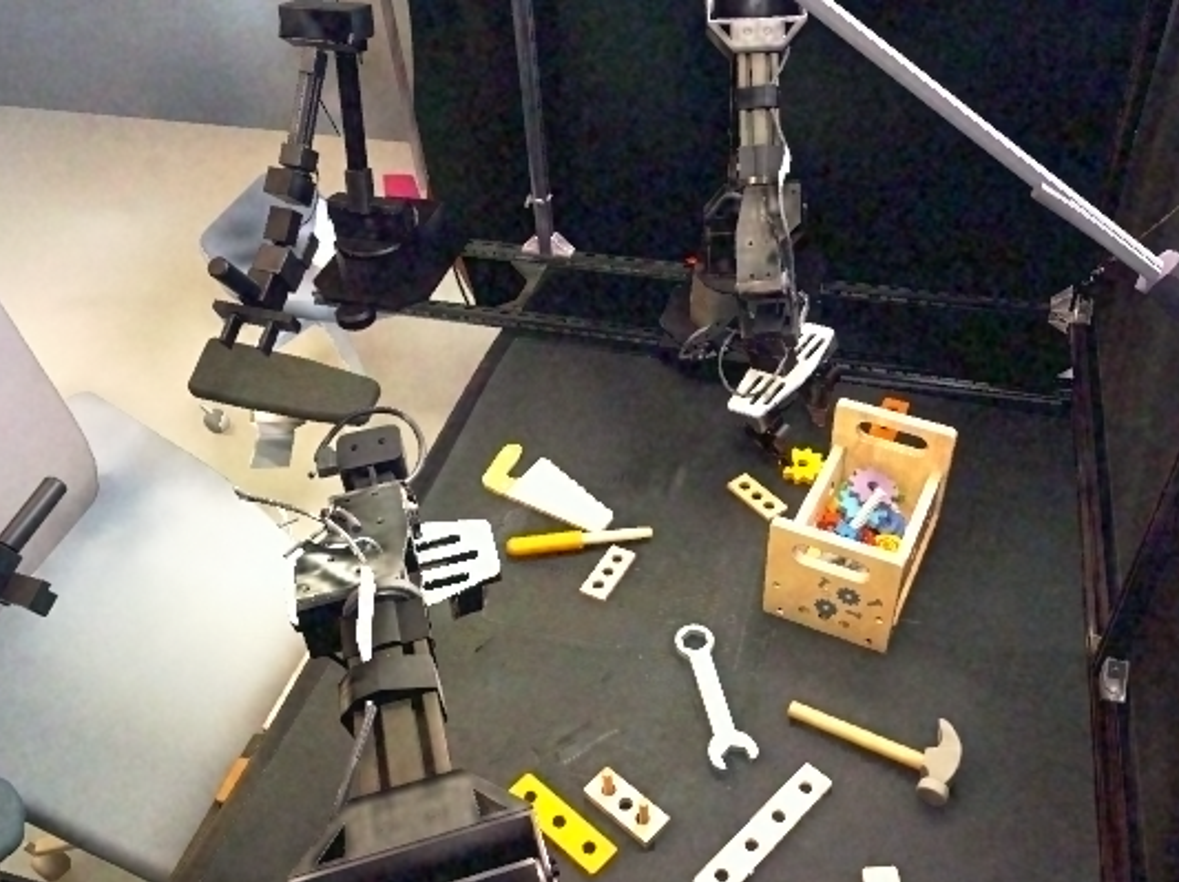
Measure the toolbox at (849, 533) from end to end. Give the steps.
Actual size ≈ 24.0 cm
Edges: (816, 629), (893, 411)
Apparent size = √((893 − 816)² + (629 − 411)²) = 231 px
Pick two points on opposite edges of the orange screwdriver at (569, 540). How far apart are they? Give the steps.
Actual size ≈ 15.8 cm
Edges: (506, 548), (652, 531)
Apparent size = √((652 − 506)² + (548 − 531)²) = 147 px
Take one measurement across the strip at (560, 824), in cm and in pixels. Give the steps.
Actual size ≈ 11.0 cm
Edges: (514, 784), (606, 864)
Apparent size = √((606 − 514)² + (864 − 784)²) = 122 px
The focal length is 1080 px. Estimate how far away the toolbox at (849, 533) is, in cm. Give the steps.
Depth = focal length × actual size / apparent size = 1080 × 24.0 / 231 = 112.2 cm
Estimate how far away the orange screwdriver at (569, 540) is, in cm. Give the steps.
Depth = focal length × actual size / apparent size = 1080 × 15.8 / 147 = 116.1 cm
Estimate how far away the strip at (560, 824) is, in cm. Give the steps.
Depth = focal length × actual size / apparent size = 1080 × 11.0 / 122 = 97.4 cm
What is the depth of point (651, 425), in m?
1.322
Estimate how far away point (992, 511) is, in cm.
119.3
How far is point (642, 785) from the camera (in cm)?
96.0
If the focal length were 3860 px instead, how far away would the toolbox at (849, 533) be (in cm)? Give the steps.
Depth = focal length × actual size / apparent size = 3860 × 24.0 / 231 = 401.0 cm
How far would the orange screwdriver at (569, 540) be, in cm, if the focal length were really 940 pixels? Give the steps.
Depth = focal length × actual size / apparent size = 940 × 15.8 / 147 = 101.0 cm
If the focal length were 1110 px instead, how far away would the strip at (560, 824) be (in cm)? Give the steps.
Depth = focal length × actual size / apparent size = 1110 × 11.0 / 122 = 100.1 cm
